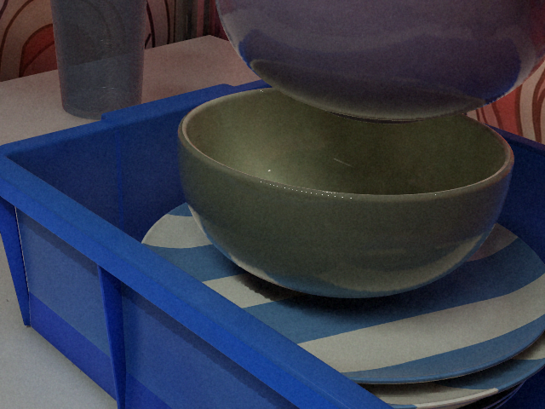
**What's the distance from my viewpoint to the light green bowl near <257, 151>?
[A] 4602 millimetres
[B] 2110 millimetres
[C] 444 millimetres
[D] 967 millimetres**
[C]

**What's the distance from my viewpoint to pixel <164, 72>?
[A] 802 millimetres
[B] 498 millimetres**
[A]

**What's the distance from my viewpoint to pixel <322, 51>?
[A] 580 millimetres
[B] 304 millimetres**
[B]

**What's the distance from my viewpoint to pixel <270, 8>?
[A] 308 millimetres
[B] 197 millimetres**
[A]

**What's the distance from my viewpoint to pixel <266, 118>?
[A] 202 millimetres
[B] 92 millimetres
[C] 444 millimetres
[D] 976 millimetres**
[C]

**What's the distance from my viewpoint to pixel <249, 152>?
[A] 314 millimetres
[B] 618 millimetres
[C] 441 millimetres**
[C]

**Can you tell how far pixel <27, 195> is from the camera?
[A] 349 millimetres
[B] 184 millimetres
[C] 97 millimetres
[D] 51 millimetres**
[A]

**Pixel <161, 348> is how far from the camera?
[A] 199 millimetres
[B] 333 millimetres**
[B]

